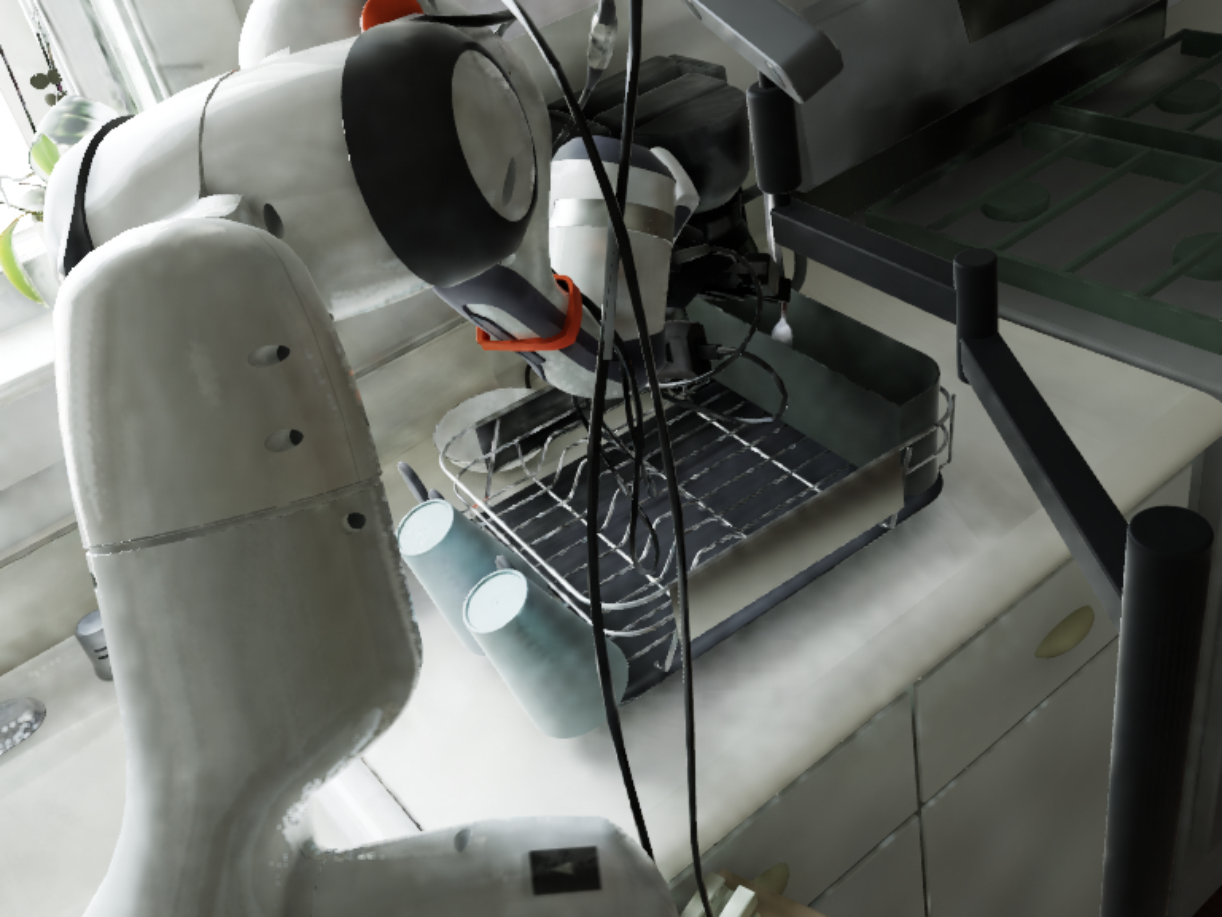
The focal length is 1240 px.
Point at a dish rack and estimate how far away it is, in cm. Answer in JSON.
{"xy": [796, 535], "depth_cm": 98.6}
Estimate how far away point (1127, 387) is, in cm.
121.7
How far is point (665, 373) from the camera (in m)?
0.996
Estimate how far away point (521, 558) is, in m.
1.047
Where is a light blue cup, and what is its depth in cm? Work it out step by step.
Position in the image: (543, 672)
Edges: (492, 573), (598, 727)
Size in the image = sqrt((598 - 492)**2 + (727 - 573)**2) = 187 px
True size ~ 14.5 cm
Distance = focal length * true size / size in the image = 1240 * 14.5 / 187 = 96.1 cm
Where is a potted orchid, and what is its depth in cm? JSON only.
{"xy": [66, 117], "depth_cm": 101.5}
